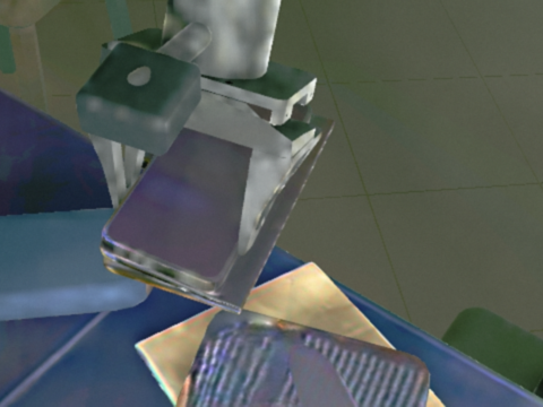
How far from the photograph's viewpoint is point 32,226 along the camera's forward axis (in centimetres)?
62.2

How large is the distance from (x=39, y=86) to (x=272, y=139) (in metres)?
1.150

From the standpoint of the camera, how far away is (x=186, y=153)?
0.528 m

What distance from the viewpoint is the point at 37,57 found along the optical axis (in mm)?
1471

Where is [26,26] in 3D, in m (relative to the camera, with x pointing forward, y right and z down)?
(1.419, -0.398, -0.288)

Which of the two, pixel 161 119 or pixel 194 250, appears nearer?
pixel 161 119

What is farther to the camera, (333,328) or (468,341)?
(468,341)

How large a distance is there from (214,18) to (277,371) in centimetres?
23.8

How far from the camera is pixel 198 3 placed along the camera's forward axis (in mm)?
423

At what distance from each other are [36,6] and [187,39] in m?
1.086

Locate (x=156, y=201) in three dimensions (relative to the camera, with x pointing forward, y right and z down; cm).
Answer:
(49.9, -6.6, -0.1)

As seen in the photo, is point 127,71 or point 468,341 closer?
point 127,71

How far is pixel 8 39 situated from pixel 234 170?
1.518 m

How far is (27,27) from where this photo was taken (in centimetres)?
142.7

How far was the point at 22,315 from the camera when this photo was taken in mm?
597

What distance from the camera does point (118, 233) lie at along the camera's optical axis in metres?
0.480

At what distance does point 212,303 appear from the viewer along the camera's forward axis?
477 millimetres
